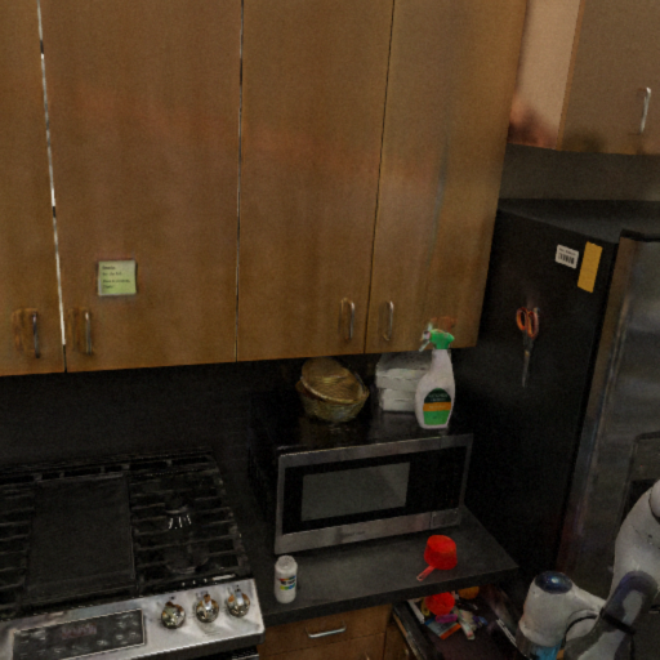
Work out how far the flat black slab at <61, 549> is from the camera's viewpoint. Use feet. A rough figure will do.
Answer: It's roughly 5 ft from the lens.
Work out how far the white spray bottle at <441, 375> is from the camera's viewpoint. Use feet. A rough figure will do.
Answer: It's roughly 6 ft from the lens.
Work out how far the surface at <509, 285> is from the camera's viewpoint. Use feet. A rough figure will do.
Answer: It's roughly 6 ft from the lens.
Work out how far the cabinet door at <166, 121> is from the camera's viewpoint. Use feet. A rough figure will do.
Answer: It's roughly 5 ft from the lens.
